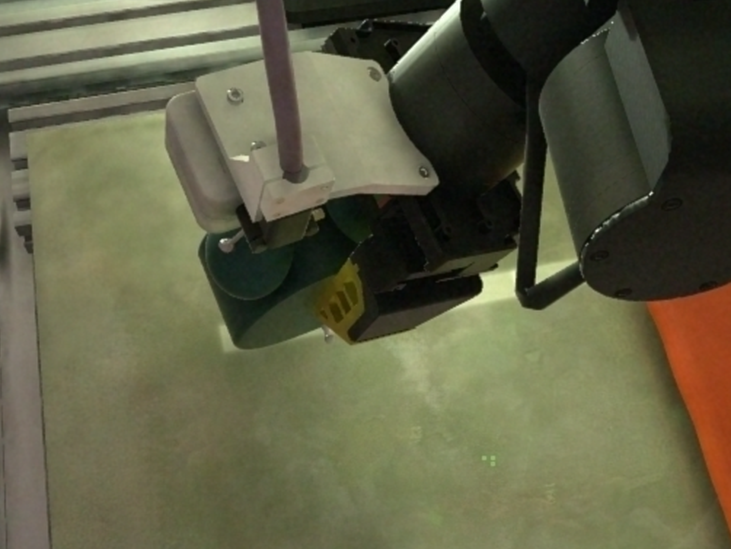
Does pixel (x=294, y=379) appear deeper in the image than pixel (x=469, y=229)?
Yes

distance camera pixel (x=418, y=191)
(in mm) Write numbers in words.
Three hundred eleven millimetres

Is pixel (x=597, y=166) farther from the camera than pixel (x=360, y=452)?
No

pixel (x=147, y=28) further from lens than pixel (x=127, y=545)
Yes

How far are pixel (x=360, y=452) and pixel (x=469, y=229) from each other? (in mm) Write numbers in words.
One hundred fifty-two millimetres

